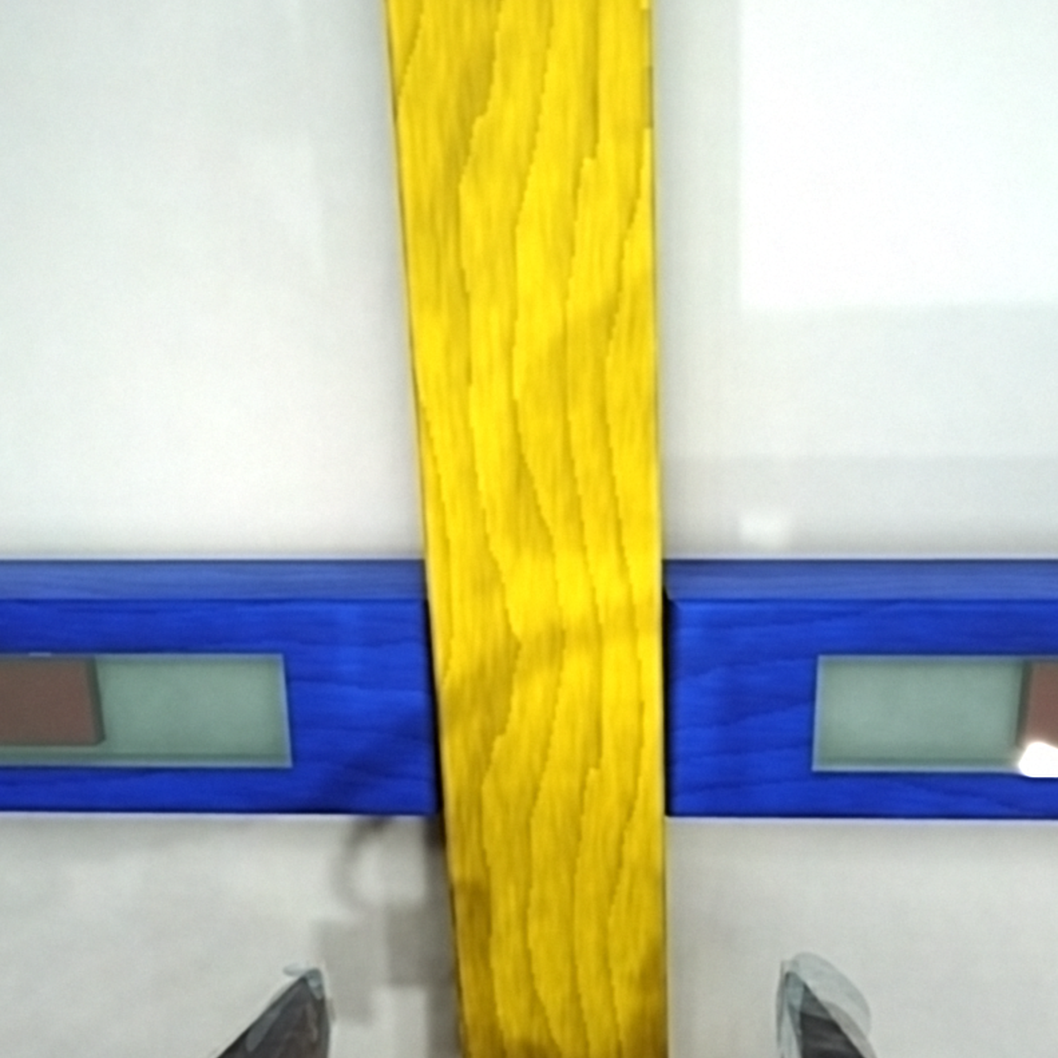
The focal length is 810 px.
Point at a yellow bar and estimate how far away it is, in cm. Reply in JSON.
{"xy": [571, 169], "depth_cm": 8.1}
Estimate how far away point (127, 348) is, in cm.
12.1
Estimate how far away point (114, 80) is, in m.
0.113
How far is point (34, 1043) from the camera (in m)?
0.145
